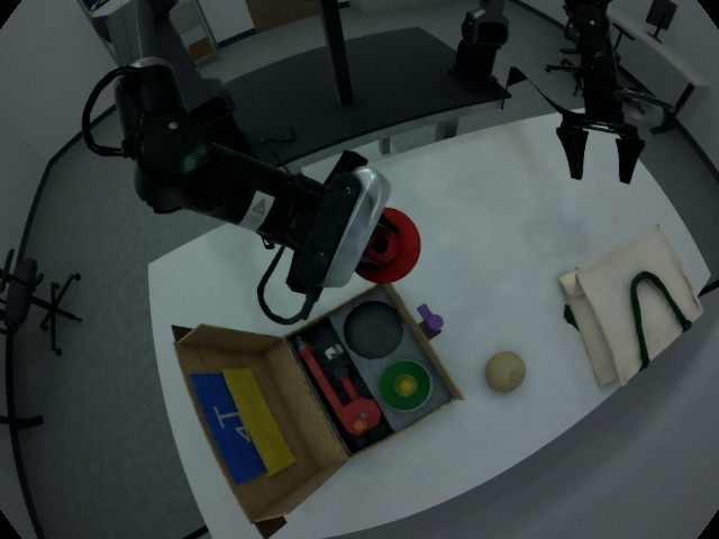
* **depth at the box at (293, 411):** 41.1 centimetres
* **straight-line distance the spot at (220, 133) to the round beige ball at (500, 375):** 63.3 centimetres
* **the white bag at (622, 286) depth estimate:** 39.6 centimetres
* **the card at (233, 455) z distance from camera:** 25.4 centimetres
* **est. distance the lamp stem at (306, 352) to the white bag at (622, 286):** 57.5 centimetres
